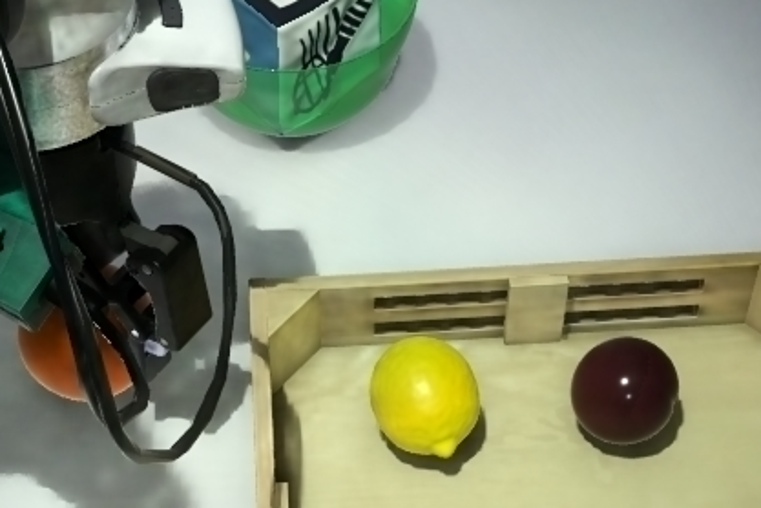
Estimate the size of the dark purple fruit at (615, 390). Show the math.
Real span ≈ 5.3 cm
Edge pixels: (569, 390), (678, 390)
Apparent span = 678 - 569 = 109 px
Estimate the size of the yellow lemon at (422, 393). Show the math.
Real span ≈ 5.6 cm
Edge pixels: (383, 354), (465, 436)
Apparent span = √((465 - 383)² + (436 - 354)²) = 116 px
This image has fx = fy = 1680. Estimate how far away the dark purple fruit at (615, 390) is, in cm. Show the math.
Depth = focal length × real span / apparent span = 1680 × 5.3 / 109 = 81.7 cm
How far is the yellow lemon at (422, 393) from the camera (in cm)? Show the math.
Depth = focal length × real span / apparent span = 1680 × 5.6 / 116 = 81.1 cm
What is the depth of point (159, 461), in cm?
58.6
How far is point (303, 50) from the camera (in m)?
0.948
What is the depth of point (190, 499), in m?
0.829
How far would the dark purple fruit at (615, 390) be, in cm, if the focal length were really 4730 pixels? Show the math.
Depth = focal length × real span / apparent span = 4730 × 5.3 / 109 = 230.0 cm
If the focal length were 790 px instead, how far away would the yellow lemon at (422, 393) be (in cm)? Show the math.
Depth = focal length × real span / apparent span = 790 × 5.6 / 116 = 38.1 cm
